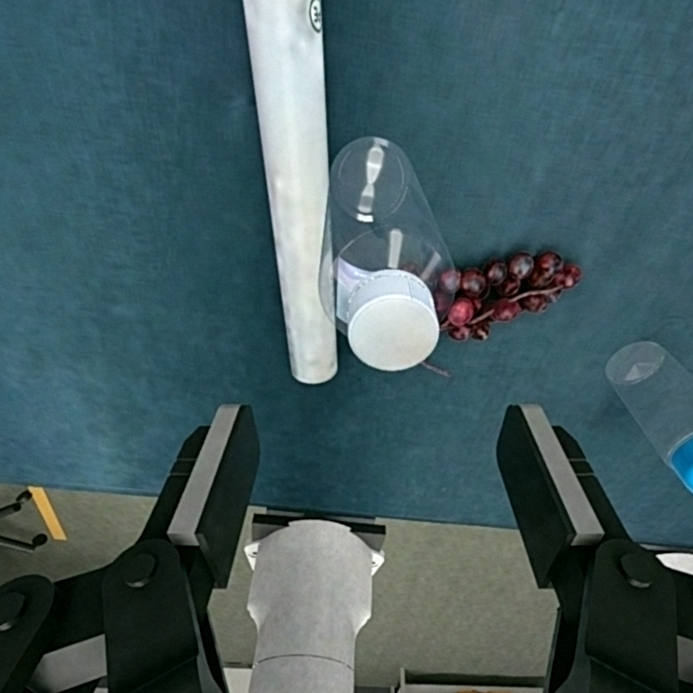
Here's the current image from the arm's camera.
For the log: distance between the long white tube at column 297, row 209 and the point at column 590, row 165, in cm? Straight line: 19.7 cm.
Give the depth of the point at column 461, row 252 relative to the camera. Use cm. About 31.2 cm from the camera.
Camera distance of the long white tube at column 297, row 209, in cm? I'd estimate 26.1 cm.
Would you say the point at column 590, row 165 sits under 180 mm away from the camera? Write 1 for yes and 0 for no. 0
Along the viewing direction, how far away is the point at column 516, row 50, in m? Close to 0.241 m.
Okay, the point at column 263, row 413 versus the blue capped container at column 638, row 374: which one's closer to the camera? Pretty sure it's the blue capped container at column 638, row 374.
